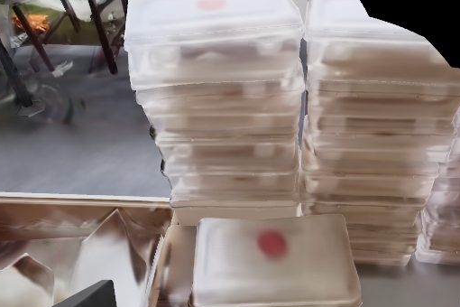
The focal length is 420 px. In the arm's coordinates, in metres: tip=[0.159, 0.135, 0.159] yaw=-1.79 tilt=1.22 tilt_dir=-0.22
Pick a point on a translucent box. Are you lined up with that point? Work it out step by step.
Translucent box: pixel (294, 287)
Spot straight below the gripper: below the image
Gap right in the image ~ 0.006 m
Gap up in the image ~ 0.081 m
Image right, in the arm's axes = (cos(yaw), sin(yaw)) = (cos(-1.79), sin(-1.79)) = (-0.217, -0.976)
Image up, in the arm's axes = (-sin(yaw), cos(yaw)) = (0.976, -0.217)
Move = gap right * image right + gap up * image up = 0.006 * (-0.217, -0.976) + 0.081 * (0.976, -0.217) = (0.078, -0.023) m
Goal = tip + move = (0.159, 0.135) + (0.078, -0.023) = (0.237, 0.112) m
Length of the move = sqrt(0.078**2 + (-0.023)**2) = 0.081 m
Lined up (within 0.02 m)? 0.081 >= 0.02, so no
